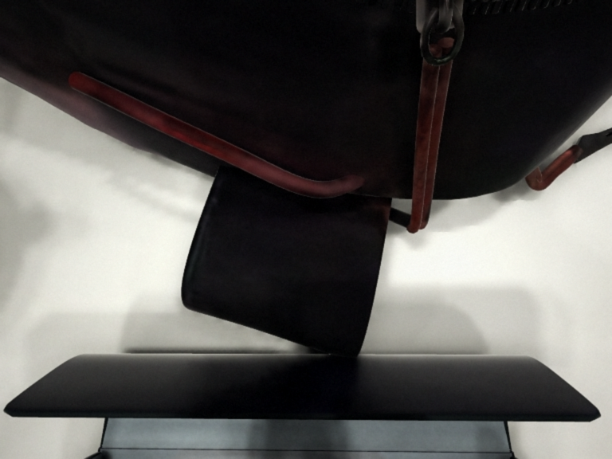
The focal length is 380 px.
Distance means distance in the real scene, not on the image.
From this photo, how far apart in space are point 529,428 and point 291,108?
15.6 centimetres

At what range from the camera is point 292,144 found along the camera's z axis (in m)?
0.113

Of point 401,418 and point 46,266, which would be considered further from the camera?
point 46,266

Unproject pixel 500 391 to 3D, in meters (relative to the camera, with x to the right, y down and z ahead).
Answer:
(0.057, 0.047, 0.110)

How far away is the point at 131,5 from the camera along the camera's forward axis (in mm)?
82

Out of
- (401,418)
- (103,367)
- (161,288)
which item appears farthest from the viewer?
(161,288)

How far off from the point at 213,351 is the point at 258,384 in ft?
0.182

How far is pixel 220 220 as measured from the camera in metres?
0.135

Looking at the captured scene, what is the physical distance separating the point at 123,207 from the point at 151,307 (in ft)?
0.162

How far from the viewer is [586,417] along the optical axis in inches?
3.90

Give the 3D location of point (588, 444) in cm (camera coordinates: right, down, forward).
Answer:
(11.3, 8.6, 15.2)

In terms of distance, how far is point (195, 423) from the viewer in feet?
0.508

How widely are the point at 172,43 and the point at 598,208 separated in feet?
0.615

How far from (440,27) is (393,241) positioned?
0.376ft

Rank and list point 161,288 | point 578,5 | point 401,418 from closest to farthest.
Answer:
point 578,5
point 401,418
point 161,288

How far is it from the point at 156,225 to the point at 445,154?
0.132m

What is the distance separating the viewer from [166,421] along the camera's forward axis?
15.5 centimetres

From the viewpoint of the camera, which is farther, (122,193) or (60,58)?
(122,193)

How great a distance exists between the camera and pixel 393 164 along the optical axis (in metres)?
0.110

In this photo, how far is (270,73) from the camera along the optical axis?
3.59 inches

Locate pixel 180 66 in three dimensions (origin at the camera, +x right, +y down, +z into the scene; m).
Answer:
(-0.031, -0.041, 0.095)

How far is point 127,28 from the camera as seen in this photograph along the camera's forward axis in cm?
8.8
